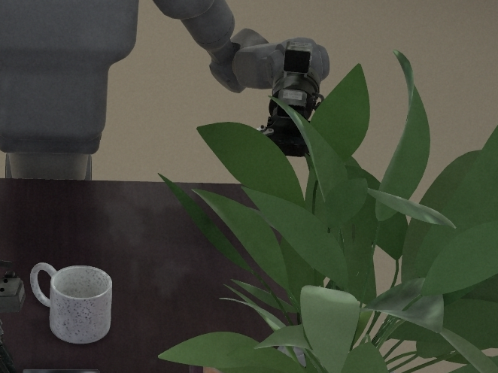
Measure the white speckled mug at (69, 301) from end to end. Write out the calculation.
Physical size ≈ 11.5 cm
Edges: (67, 342), (72, 266)
Apparent size = √((72 - 67)² + (342 - 266)²) = 76 px
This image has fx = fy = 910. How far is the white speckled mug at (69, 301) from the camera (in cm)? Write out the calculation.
Depth = focal length × physical size / apparent size = 910 × 11.5 / 76 = 137.7 cm
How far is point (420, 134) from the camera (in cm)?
92.3
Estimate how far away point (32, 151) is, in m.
1.725
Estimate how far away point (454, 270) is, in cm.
79.2
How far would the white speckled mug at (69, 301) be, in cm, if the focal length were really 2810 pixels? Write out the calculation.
Depth = focal length × physical size / apparent size = 2810 × 11.5 / 76 = 425.2 cm
